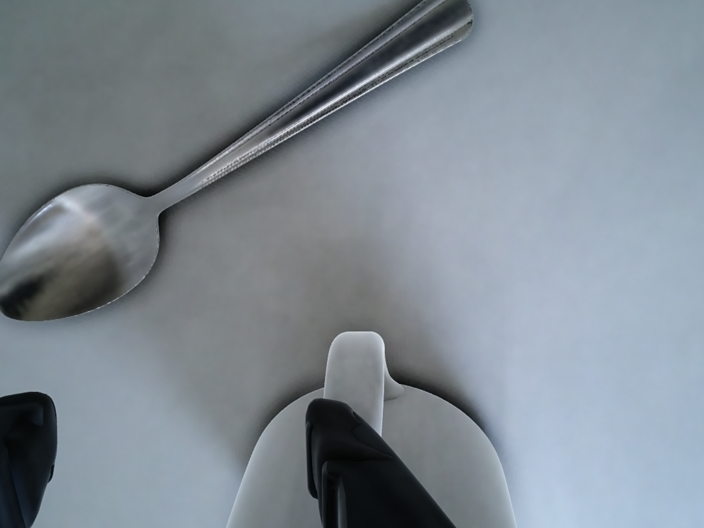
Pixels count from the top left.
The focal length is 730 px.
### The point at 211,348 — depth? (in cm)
21.9

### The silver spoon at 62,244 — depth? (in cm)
20.1

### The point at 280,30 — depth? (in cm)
17.6

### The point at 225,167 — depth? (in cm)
18.1

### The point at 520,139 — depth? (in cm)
18.3

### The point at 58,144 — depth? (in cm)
19.3

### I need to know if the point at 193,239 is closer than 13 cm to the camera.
no

